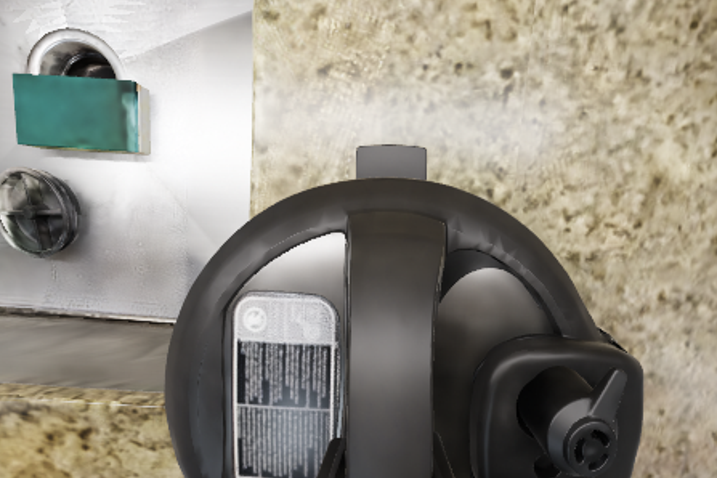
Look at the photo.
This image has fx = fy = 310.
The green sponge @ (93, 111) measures 0.074 m across.
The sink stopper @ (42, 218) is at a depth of 0.355 m.
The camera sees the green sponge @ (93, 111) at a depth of 0.329 m.
